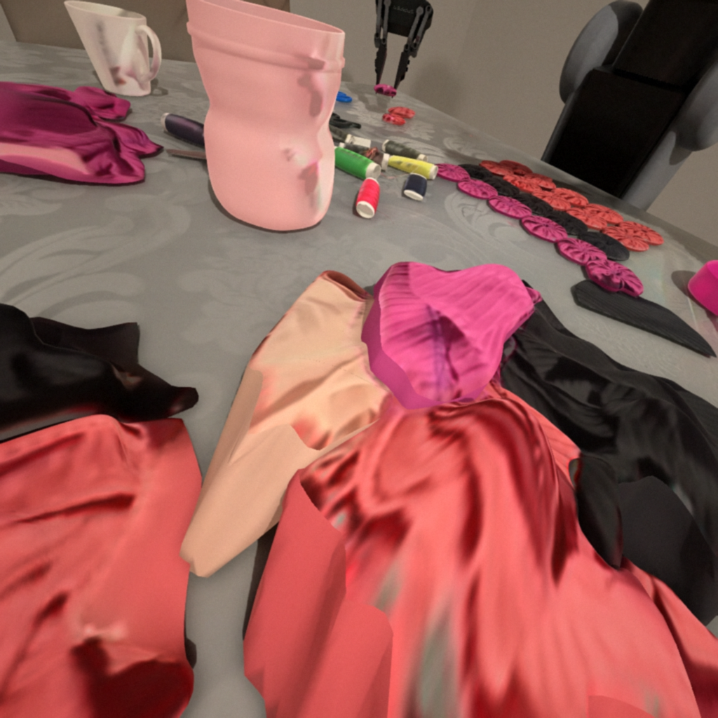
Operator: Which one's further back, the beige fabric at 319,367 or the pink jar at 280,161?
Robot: pink jar
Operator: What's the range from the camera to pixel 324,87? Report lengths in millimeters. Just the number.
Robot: 190
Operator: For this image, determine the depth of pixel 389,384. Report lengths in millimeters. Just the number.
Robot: 119
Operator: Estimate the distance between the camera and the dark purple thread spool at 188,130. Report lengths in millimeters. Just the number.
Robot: 315
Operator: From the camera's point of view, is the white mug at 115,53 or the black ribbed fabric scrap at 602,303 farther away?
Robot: white mug
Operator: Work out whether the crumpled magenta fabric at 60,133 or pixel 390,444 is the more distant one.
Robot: crumpled magenta fabric at 60,133
